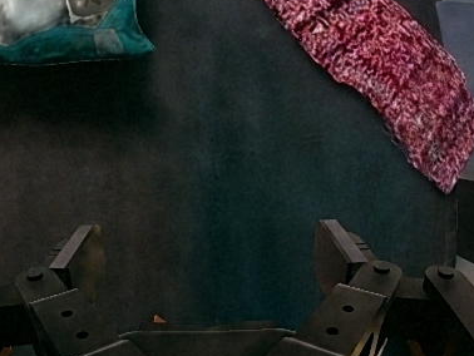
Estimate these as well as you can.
### The pink mottled strip @ (448, 152) left of the gripper? (yes/no)
no

### The spot at (284, 206) left of the gripper? (yes/no)
no

### The spot at (255, 102) left of the gripper? (yes/no)
no

### The spot at (341, 36) left of the gripper? (yes/no)
no

### Is the gripper going to be short of the pink mottled strip @ (448, 152) even after moving 10 cm in the direction it points? (yes/no)
yes

### How far should the fingers shift up or down, in the wrist frame, to be in line with the spot at (341, 36)?
up 9.5 cm

